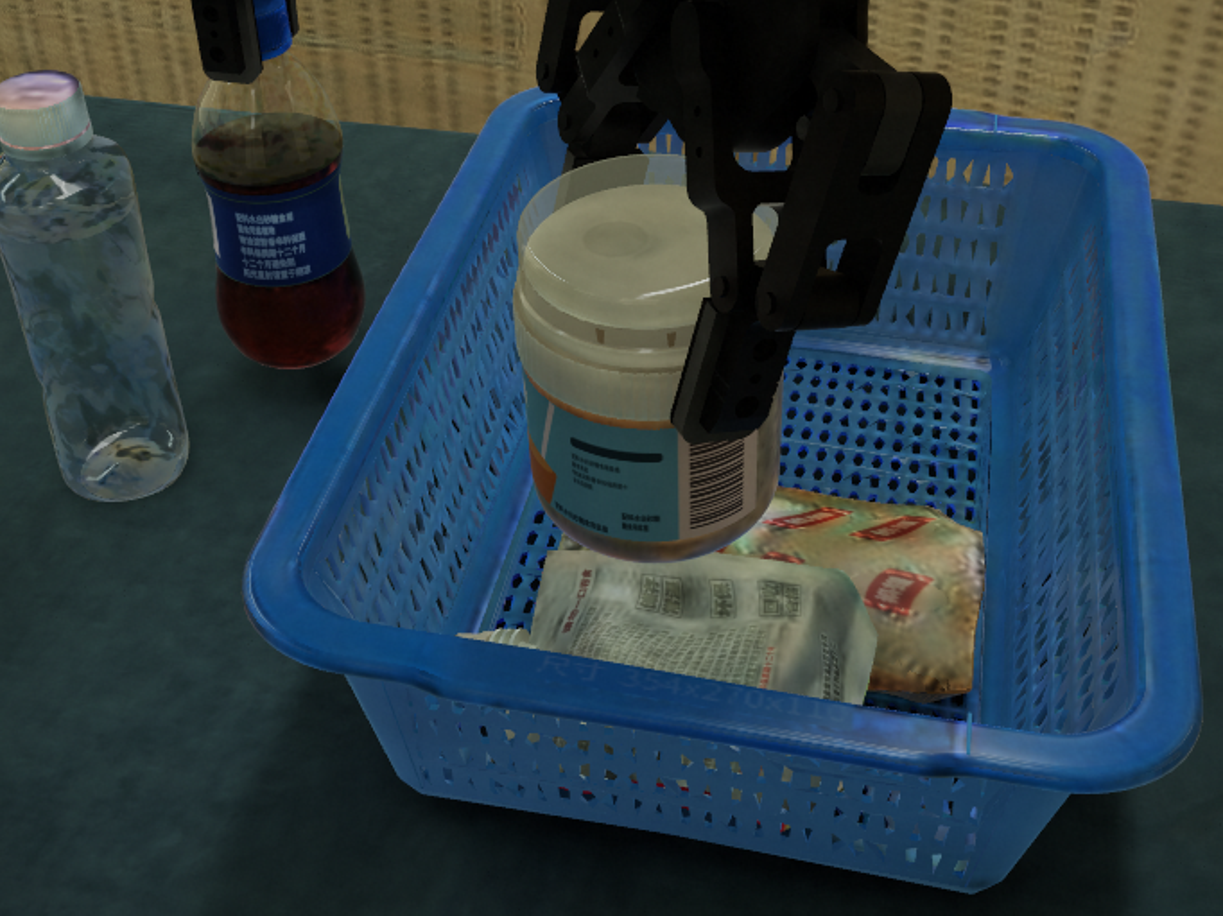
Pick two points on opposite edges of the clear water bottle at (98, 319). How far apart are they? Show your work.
Actual size: about 5.1 cm
Endpoints: (25, 335), (157, 307)
Size in pixels = sqrt((157 - 25)^2 + (335 - 307)^2) = 135 px
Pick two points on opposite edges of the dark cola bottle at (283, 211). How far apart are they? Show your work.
Actual size: about 5.4 cm
Endpoints: (211, 223), (343, 202)
Size in pixels = sqrt((343 - 211)^2 + (223 - 202)^2) = 134 px
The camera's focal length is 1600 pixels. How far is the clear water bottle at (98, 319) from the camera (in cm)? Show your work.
Distance from the camera = focal length * actual size / size in pixels = 1600 * 5.1 / 135 = 60.4 cm
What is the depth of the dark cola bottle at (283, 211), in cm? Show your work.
Distance from the camera = focal length * actual size / size in pixels = 1600 * 5.4 / 134 = 64.5 cm
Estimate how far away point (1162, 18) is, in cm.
111.8
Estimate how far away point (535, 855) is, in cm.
51.5
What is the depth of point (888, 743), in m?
0.411
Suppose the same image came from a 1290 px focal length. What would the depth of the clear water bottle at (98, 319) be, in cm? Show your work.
Distance from the camera = focal length * actual size / size in pixels = 1290 * 5.1 / 135 = 48.7 cm
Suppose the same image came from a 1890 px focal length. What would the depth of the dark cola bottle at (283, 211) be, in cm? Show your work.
Distance from the camera = focal length * actual size / size in pixels = 1890 * 5.4 / 134 = 76.2 cm
